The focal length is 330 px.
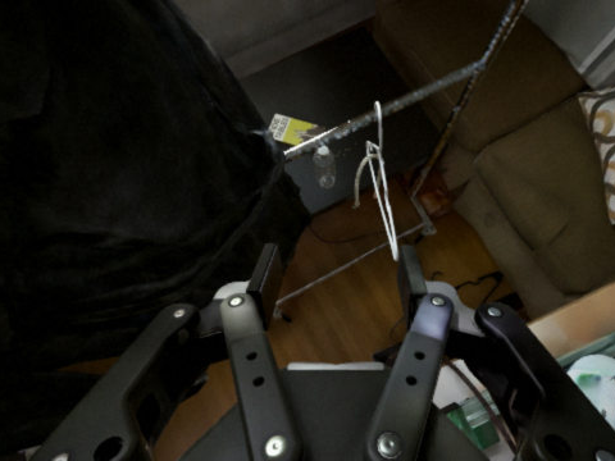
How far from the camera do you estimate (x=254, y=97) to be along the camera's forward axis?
1.147 meters

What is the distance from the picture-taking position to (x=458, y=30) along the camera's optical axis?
1145 mm

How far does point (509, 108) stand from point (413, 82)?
0.373 meters

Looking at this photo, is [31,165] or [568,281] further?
[568,281]

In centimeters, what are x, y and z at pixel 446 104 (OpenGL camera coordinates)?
(49.0, 44.2, -110.4)

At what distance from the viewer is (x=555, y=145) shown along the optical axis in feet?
3.176

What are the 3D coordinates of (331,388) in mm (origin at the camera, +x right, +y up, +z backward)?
(7, -45, -93)

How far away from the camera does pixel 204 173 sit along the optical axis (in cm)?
43.4

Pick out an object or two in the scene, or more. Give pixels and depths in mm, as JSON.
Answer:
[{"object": "clear bottle", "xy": [322, 164], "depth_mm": 877}, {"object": "orange-brown packet", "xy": [432, 200], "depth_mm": 1422}, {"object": "clothes rack", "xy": [482, 65], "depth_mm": 622}]

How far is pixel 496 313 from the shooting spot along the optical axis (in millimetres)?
107

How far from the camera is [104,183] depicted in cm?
32.3

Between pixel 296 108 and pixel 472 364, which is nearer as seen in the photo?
pixel 472 364

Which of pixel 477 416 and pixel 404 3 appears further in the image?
pixel 404 3

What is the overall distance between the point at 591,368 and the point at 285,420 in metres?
0.689

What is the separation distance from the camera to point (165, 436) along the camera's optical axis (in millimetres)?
1326

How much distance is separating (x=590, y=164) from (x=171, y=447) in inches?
69.97

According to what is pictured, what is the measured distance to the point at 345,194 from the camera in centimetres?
102.3

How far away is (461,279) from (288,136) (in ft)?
3.036
